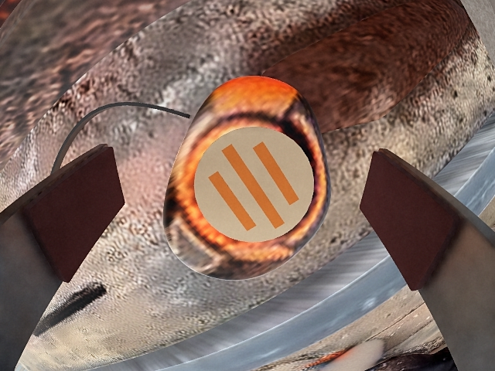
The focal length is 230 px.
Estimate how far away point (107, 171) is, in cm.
6.8
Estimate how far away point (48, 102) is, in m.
0.098
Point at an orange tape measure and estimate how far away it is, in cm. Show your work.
Position in the image: (244, 209)
Opposite edges: (176, 156), (328, 206)
Size in the image = √((328 - 176)² + (206 - 156)²) = 160 px
True size ≈ 5.9 cm
Depth = focal length × true size / size in the image = 230 × 5.9 / 160 = 8.5 cm
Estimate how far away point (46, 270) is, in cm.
4.0
